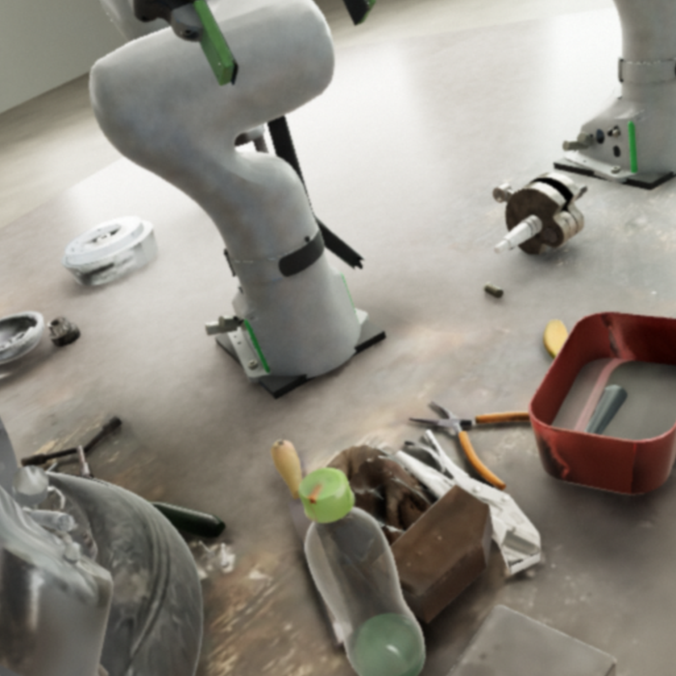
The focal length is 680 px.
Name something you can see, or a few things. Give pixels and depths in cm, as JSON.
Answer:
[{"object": "silver locking pliers", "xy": [507, 529], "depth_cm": 56.5}, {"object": "red plastic tray", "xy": [655, 347], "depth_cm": 67.6}, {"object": "clear bottle", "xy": [368, 629], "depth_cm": 43.4}, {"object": "brown block", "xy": [423, 548], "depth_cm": 52.4}]

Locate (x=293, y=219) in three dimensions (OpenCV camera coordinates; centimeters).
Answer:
(-4.8, -12.6, 80.0)

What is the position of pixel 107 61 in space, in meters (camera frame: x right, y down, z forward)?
(-0.214, -0.251, 0.706)

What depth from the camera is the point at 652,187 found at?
1070 millimetres

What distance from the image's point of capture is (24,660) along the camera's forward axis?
32.3 centimetres

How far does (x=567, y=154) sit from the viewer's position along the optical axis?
123.1 cm

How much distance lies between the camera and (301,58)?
744mm

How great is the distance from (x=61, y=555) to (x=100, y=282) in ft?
3.41

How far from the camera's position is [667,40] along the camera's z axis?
3.313 feet

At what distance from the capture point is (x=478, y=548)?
51.8 centimetres

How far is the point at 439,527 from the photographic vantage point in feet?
1.77

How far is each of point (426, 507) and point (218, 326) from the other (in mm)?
458

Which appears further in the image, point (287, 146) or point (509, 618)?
point (287, 146)

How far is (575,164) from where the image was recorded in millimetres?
1198

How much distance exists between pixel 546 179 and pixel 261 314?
0.43 metres

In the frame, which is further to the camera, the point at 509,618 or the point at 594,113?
the point at 594,113

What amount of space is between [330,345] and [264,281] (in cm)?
11.6
